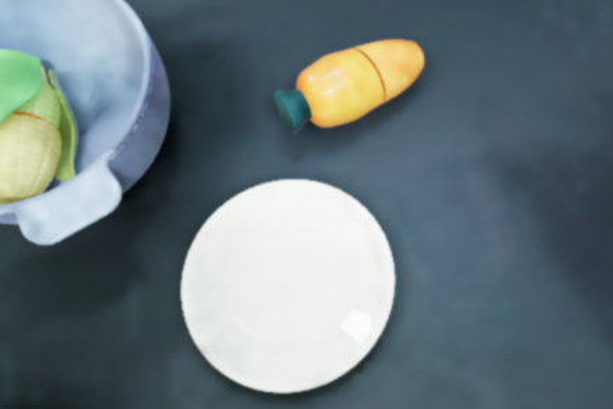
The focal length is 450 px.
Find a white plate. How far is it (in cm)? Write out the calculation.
Position in the image: (290, 311)
Edges: (181, 285), (394, 285)
Size in the image = 394 - 181 = 213 px
True size ~ 9.8 cm
Distance from the camera = focal length * true size / size in the image = 450 * 9.8 / 213 = 20.7 cm
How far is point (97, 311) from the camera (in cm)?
21.5
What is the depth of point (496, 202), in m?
0.231
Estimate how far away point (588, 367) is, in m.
0.206
